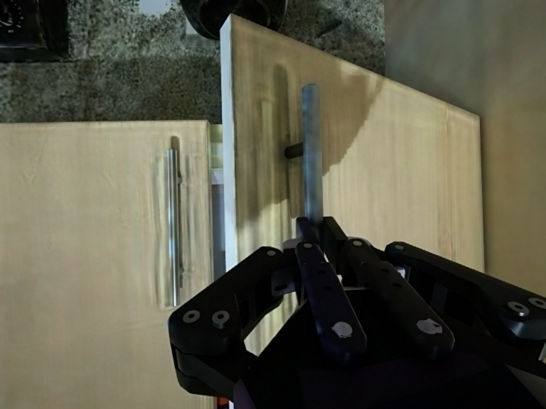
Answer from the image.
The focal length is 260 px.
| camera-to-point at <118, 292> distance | 367 millimeters |
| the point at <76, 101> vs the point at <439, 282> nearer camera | the point at <439, 282> |
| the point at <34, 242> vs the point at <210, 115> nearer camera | the point at <34, 242> |
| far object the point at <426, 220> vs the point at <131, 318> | the point at <131, 318> |
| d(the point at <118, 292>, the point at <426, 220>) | 417 millimeters |
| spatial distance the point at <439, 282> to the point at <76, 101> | 846 millimeters |
